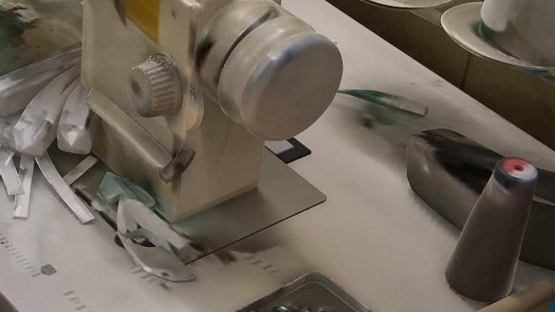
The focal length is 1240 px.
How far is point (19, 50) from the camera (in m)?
1.211
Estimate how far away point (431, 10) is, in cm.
112.5
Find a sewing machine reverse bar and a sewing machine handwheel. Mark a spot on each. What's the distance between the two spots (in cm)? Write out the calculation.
Sewing machine reverse bar: at (157, 159), depth ~ 96.9 cm
Sewing machine handwheel: at (272, 64), depth ~ 89.0 cm
Gap in the image plane ~ 11.3 cm
Depth gap = 96.9 - 89.0 = 7.9 cm
Straight-line distance = sqrt(gap in the image plane**2 + depth gap**2) = sqrt(11.3**2 + 7.9**2) = 13.8 cm
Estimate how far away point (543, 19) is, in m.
1.015
